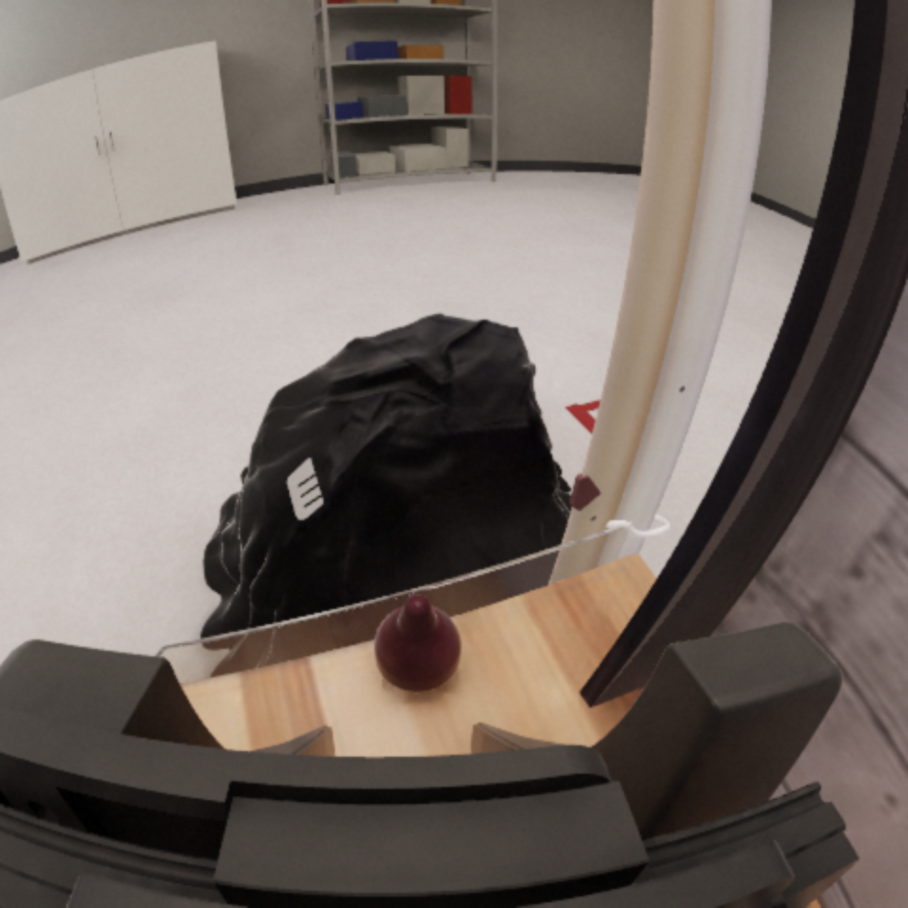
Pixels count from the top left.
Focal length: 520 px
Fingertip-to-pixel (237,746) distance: 63 millimeters.
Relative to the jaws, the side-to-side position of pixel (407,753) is 2 millimeters right.
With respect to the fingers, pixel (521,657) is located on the right.
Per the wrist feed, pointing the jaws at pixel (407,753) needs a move down.
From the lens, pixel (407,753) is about 157 millimeters away.
